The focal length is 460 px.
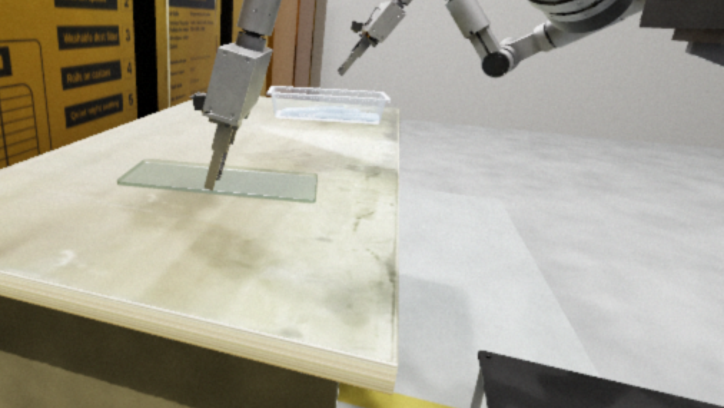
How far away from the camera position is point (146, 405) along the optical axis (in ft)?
1.82

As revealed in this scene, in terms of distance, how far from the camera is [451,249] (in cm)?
233.5

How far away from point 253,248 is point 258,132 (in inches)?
20.69

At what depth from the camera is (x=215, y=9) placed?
1.53m

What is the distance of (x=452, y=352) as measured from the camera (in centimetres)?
162.3

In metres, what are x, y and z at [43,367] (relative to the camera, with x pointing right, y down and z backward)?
(-0.443, 0.228, -0.552)

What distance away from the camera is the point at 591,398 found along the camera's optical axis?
1.05 m

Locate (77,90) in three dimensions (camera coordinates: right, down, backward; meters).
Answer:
(-0.591, -0.235, -0.810)

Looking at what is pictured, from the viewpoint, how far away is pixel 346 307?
0.41 metres

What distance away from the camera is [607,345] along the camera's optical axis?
1.83m

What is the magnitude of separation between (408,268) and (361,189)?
1446 mm

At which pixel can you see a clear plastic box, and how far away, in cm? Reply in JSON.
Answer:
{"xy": [342, 103], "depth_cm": 109.8}

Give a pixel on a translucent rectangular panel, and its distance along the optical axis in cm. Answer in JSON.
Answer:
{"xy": [275, 188], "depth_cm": 64.4}

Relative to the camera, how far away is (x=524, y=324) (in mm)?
1856

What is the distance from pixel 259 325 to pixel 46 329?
14.96 inches

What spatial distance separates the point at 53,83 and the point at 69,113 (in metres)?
0.07
